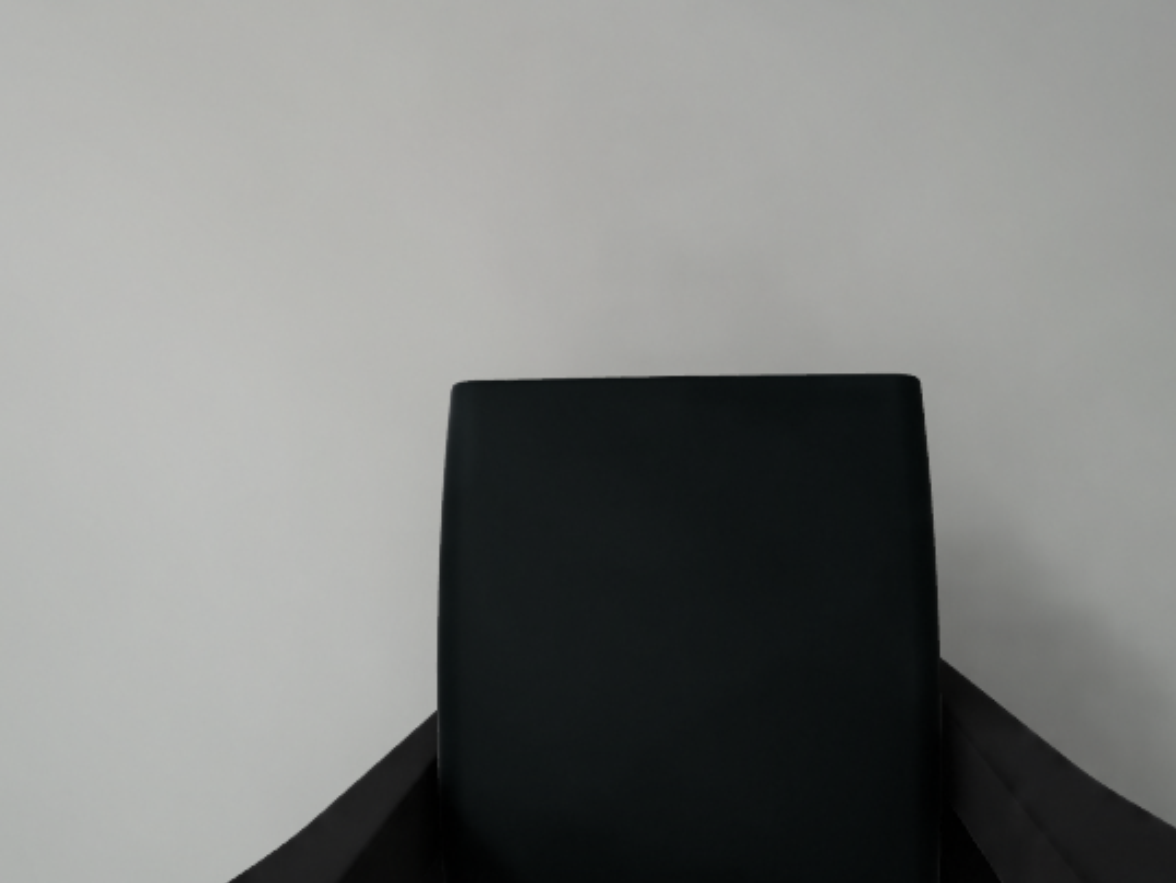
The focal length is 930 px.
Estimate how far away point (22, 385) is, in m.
0.18
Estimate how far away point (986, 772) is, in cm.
7.9
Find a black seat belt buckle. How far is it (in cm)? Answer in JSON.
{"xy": [711, 842], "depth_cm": 8.5}
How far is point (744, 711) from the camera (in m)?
0.09
